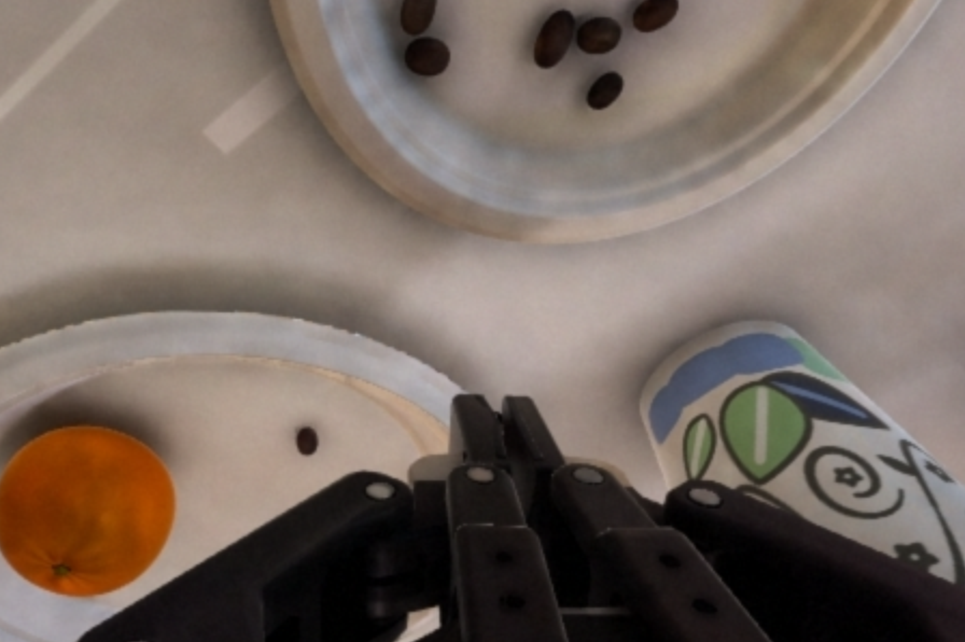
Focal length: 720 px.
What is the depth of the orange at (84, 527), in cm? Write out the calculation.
True size ~ 5.1 cm
Opposite edges: (84, 427), (84, 596)
Size in pixels = 596 - 427 = 169 px
Distance = focal length * true size / size in pixels = 720 * 5.1 / 169 = 21.7 cm
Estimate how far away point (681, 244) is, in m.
0.218
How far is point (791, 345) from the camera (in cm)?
23.2
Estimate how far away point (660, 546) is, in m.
0.099
